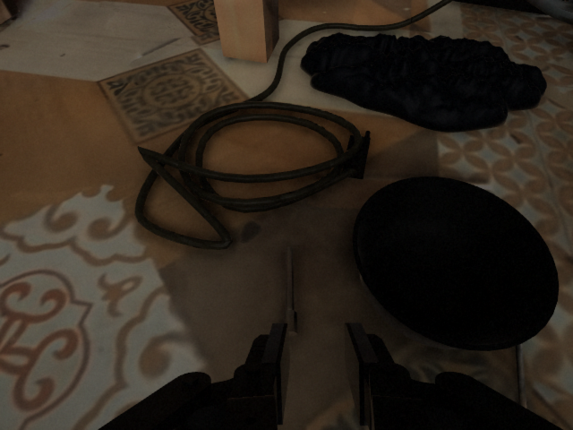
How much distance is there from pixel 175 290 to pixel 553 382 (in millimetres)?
215

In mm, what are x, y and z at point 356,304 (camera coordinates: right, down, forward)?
(42, 53, 206)

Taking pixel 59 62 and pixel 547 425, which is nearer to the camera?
pixel 547 425

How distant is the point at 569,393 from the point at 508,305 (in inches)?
2.01

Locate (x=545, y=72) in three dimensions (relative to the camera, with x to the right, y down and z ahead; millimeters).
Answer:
(262, -145, 349)

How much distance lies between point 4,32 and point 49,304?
377 mm

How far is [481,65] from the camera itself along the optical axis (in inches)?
12.07

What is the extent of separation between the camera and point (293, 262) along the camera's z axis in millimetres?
219

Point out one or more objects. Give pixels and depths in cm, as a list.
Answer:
- coiled cord (359, 145): 26.3 cm
- thin brown rod (288, 316): 19.5 cm
- black bowl (443, 295): 20.5 cm
- dark blue cloth (468, 95): 29.4 cm

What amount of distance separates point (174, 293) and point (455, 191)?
182mm

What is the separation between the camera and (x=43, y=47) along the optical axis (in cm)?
38.1

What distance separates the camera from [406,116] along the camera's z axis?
0.989 ft

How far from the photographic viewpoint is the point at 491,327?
182 mm

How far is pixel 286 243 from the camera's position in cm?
23.2

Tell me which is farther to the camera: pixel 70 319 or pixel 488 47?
pixel 488 47

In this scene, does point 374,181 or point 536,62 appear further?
point 536,62

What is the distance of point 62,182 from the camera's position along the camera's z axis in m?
0.26

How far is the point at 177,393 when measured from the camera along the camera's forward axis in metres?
0.10
